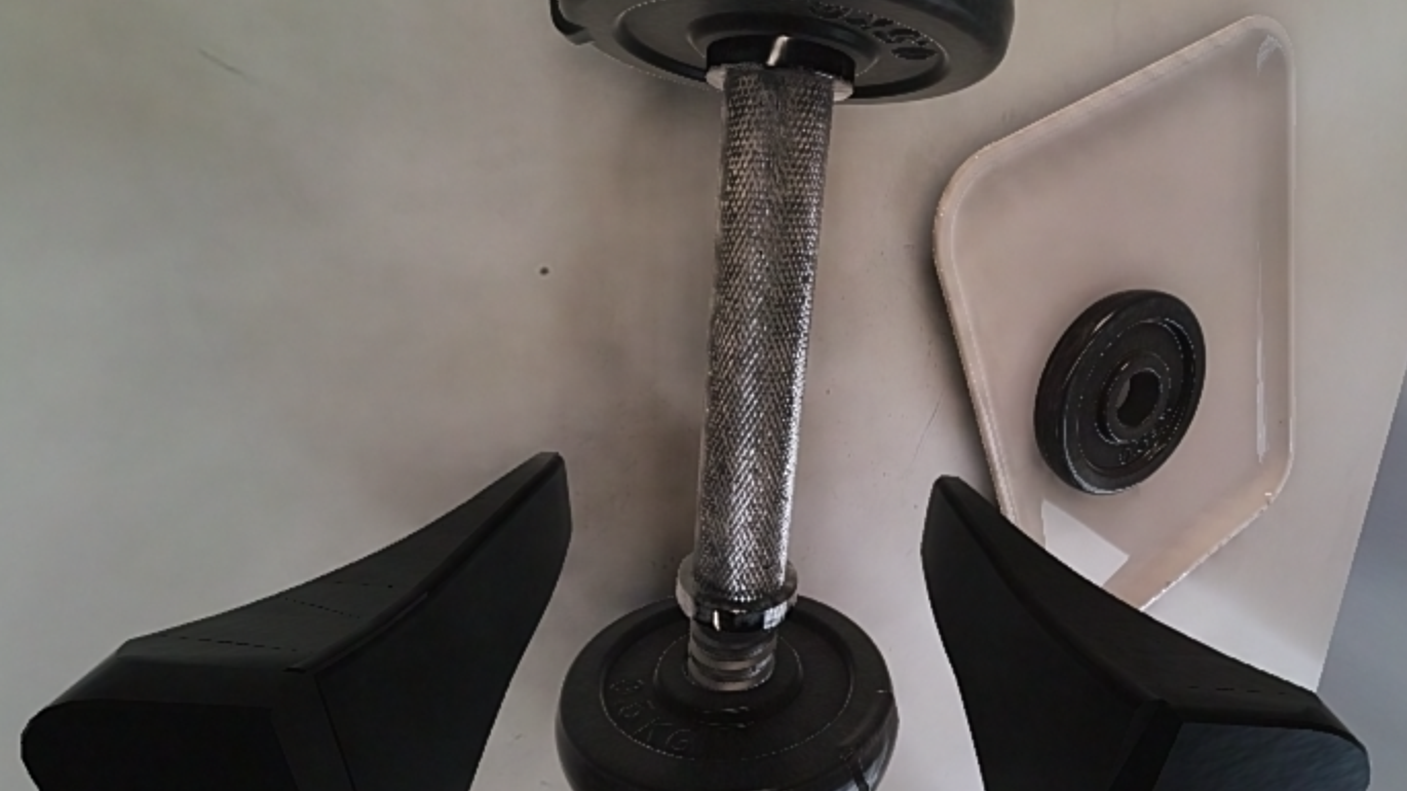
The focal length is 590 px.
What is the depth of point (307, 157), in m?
0.139
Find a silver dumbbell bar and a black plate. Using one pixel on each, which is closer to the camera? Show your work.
Silver dumbbell bar: pixel (742, 518), depth ~ 14.3 cm
Black plate: pixel (933, 25), depth ~ 10.0 cm
Depths: 10.0 < 14.3
Answer: black plate
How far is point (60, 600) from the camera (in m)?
0.142
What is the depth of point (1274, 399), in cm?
31.9
